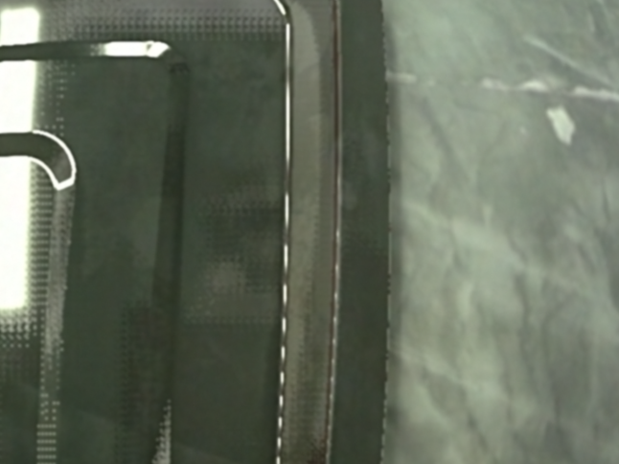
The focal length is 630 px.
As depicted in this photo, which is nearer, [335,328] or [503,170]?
[335,328]

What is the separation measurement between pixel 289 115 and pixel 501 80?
2.04 inches

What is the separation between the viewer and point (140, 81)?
13.0 centimetres

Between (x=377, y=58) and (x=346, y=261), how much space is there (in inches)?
1.68

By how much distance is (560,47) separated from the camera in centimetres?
14.6

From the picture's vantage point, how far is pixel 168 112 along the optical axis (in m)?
0.129

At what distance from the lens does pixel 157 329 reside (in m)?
0.120

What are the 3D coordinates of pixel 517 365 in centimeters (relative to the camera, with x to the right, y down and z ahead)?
(4.6, 2.8, 12.9)

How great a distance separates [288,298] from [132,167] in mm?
42

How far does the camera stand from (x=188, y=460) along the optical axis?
0.117 meters

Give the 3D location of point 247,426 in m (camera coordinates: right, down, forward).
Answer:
(-0.012, 0.038, 0.119)

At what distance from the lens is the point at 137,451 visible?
0.375ft

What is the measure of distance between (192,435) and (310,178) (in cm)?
5.6

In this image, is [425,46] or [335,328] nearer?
[335,328]

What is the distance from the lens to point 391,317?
12.8cm

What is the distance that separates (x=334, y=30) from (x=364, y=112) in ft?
0.063

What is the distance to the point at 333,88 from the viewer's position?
0.405ft

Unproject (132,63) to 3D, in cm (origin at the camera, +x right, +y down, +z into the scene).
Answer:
(-3.8, -3.8, 13.0)

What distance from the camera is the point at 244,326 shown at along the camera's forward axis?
12.3 centimetres

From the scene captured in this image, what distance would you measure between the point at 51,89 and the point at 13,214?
1.14 inches
